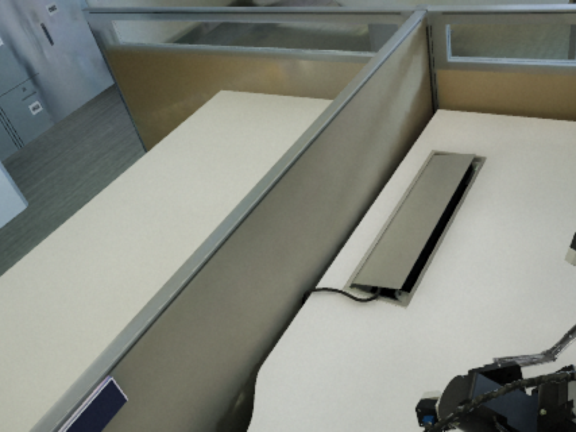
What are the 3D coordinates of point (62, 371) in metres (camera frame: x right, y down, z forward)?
(-0.446, 0.309, 1.123)

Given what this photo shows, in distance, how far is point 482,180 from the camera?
4.183 feet

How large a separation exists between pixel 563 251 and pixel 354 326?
42.6 cm

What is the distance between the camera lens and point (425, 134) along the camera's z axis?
4.822 ft

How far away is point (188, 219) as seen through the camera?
1421 millimetres

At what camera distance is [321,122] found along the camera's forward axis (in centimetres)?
109.0

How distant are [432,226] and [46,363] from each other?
0.839 m

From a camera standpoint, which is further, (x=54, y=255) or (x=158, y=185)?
(x=158, y=185)

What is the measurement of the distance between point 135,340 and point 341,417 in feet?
1.178

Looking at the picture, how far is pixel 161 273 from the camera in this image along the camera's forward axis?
128.4cm

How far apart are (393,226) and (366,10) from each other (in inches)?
24.65

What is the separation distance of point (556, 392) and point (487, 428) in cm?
8.9

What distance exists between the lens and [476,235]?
1.145 metres

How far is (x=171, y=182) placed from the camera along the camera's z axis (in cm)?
157.2

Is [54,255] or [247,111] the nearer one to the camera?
[54,255]

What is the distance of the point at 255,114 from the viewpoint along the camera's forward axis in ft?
5.816

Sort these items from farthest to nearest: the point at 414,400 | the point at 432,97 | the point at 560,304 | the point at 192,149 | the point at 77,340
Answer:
1. the point at 192,149
2. the point at 432,97
3. the point at 77,340
4. the point at 560,304
5. the point at 414,400

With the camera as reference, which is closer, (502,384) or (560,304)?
(502,384)

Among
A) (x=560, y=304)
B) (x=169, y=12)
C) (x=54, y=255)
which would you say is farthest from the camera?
(x=169, y=12)

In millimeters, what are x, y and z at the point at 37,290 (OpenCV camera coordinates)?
(-592, 177, 1339)

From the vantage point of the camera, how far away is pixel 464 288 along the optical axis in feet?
3.437

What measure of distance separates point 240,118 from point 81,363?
922mm

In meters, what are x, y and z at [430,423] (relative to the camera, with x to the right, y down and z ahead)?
(0.187, 0.271, 0.730)
